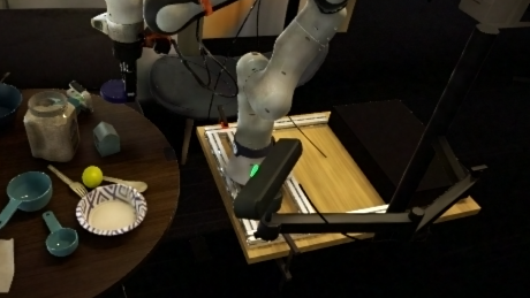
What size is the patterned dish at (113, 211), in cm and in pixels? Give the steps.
Real size ≈ 15.1 cm
Edge pixels: (76, 209), (146, 209)
Apparent size = 146 − 76 = 70 px
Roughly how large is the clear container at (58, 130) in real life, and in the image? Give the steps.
Real size ≈ 17.2 cm
Edge pixels: (46, 92), (56, 160)
Apparent size = √((56 − 46)² + (160 − 92)²) = 69 px
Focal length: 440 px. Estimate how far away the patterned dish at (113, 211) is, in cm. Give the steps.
Depth = focal length × real size / apparent size = 440 × 15.1 / 70 = 94.9 cm
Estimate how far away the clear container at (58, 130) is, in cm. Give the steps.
Depth = focal length × real size / apparent size = 440 × 17.2 / 69 = 109.7 cm
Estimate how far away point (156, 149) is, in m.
1.203
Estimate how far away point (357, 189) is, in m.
1.528
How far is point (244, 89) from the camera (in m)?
1.238
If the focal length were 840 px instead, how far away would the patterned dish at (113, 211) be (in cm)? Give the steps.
Depth = focal length × real size / apparent size = 840 × 15.1 / 70 = 181.2 cm
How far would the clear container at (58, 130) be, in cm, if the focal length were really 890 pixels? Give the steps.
Depth = focal length × real size / apparent size = 890 × 17.2 / 69 = 221.9 cm
